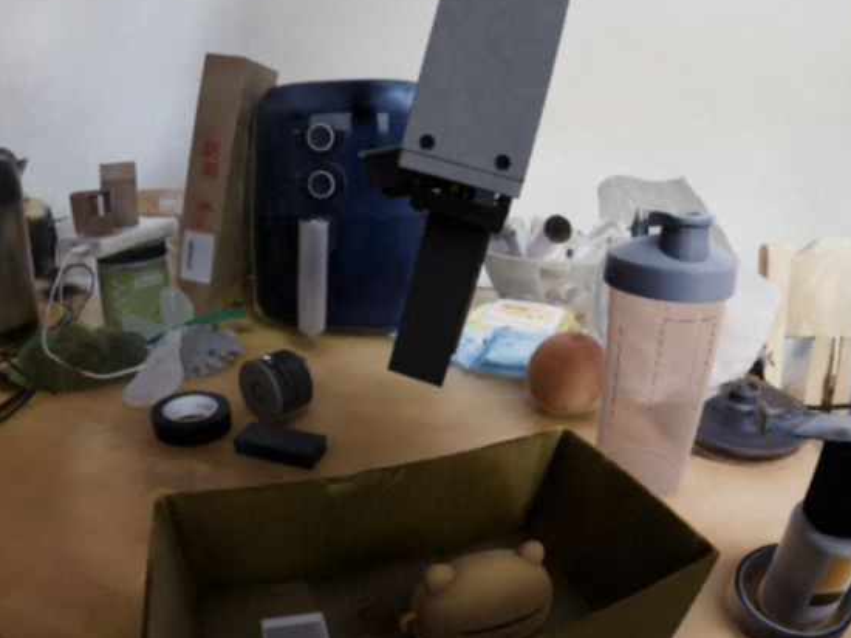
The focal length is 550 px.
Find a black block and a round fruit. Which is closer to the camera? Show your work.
Black block: at (285, 440), depth ≈ 39.0 cm
Round fruit: at (563, 355), depth ≈ 43.3 cm
Comparison: 39.0 < 43.3
Answer: black block
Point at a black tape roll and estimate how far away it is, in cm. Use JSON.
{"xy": [178, 401], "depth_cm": 44.0}
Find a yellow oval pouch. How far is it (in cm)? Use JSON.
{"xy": [455, 607], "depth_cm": 19.6}
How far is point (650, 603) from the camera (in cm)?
16.4
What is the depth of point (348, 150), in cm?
60.6
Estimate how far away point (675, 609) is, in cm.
17.2
